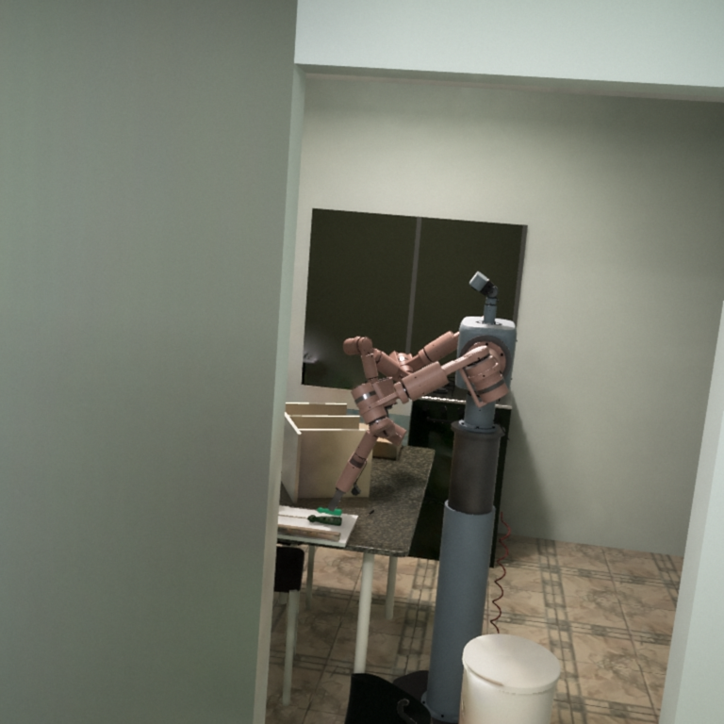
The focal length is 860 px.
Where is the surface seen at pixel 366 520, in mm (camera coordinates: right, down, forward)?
(14, 534, 2879)

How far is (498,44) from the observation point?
1.724 metres

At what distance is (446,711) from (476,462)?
92.4cm

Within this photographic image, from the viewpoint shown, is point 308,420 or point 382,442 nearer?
point 308,420

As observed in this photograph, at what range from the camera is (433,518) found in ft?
14.738

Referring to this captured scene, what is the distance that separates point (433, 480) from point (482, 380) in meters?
2.045

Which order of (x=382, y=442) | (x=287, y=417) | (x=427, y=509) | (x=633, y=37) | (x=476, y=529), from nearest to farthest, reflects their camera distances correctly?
1. (x=633, y=37)
2. (x=476, y=529)
3. (x=287, y=417)
4. (x=382, y=442)
5. (x=427, y=509)

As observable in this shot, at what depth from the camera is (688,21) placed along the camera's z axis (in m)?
1.664

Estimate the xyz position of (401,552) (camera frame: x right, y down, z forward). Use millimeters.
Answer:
(121, 589, 2646)

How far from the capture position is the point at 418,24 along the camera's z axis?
1.741 metres

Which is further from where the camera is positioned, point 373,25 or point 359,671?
point 359,671

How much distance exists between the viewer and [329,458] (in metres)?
3.047

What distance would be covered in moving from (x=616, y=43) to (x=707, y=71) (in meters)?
0.184

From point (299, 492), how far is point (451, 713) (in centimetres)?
95.5

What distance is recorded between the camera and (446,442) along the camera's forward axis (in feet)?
14.482

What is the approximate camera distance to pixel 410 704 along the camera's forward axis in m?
2.705

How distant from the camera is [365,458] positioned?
281.3cm
